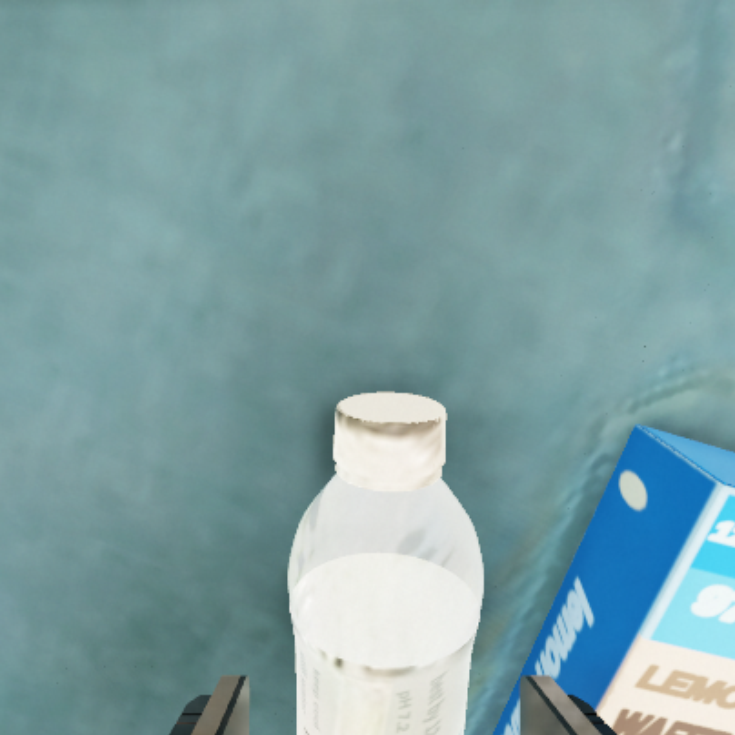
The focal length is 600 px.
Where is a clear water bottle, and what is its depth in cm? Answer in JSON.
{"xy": [408, 661], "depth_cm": 15.7}
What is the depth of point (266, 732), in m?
0.24
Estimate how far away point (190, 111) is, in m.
0.17
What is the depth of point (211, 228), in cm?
17.6
